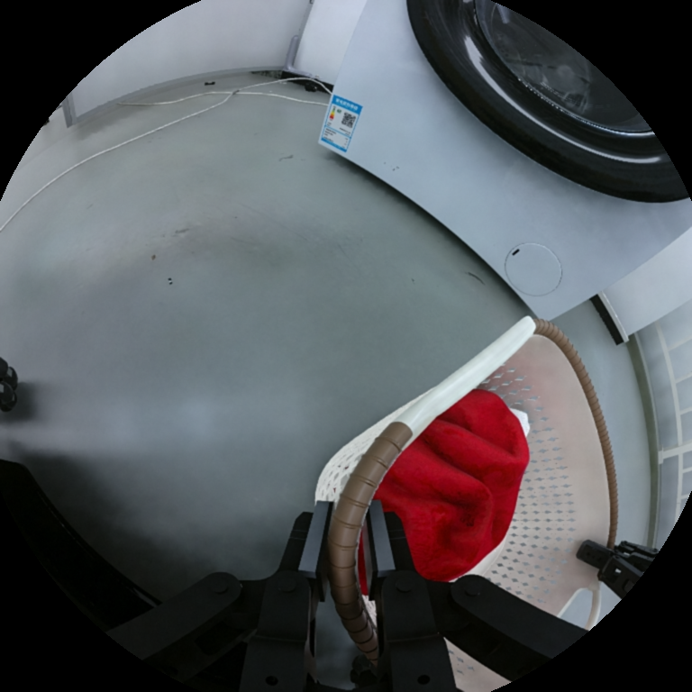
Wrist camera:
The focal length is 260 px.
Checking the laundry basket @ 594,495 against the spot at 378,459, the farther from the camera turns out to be the laundry basket @ 594,495.
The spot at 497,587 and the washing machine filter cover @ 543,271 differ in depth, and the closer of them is the spot at 497,587.
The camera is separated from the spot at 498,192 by 31 cm.
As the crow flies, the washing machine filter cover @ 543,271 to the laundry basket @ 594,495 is 36 cm.
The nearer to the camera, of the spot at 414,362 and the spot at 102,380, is the spot at 102,380.
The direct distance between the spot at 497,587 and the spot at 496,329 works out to 43 cm.
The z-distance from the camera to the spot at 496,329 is 39 cm.
